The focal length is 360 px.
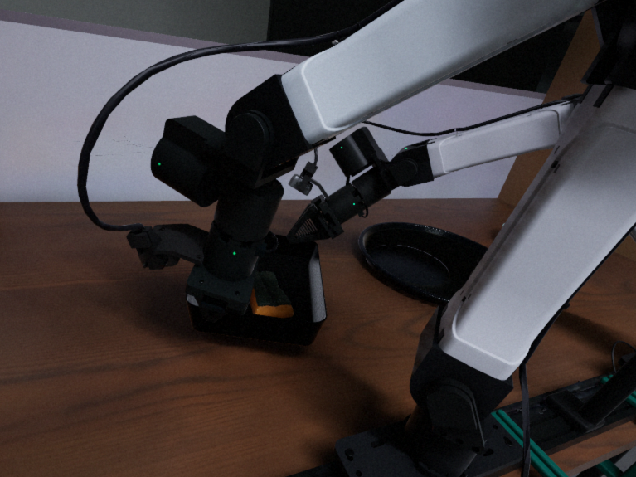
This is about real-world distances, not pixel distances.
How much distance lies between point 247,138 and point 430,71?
0.421 feet

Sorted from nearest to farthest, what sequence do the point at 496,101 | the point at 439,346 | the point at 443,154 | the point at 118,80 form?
the point at 439,346
the point at 443,154
the point at 118,80
the point at 496,101

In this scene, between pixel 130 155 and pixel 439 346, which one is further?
pixel 130 155

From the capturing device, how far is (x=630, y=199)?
222mm

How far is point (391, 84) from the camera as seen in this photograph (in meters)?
0.24

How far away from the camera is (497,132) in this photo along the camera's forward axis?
55.6cm

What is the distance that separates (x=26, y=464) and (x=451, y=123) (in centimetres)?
126.4

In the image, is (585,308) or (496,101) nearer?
(585,308)

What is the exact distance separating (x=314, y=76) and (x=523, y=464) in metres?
0.33

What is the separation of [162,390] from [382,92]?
396 millimetres

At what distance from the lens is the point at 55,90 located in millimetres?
680

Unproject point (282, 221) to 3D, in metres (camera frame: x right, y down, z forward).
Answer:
(-0.098, -0.041, 0.907)

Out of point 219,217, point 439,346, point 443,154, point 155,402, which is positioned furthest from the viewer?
point 443,154

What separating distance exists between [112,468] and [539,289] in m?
0.40

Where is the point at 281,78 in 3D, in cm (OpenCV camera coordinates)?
(-2.9, -11.5, 26.2)

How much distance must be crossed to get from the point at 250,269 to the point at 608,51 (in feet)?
1.01

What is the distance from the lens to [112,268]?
1.946 feet

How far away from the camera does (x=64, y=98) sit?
2.271 feet

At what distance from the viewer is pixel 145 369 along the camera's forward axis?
425 millimetres

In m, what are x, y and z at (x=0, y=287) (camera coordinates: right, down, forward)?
(-0.494, 0.075, 0.493)

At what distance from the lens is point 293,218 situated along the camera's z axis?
0.94 meters

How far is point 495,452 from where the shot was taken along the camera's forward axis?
0.38m

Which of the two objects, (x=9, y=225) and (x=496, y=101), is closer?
(x=9, y=225)
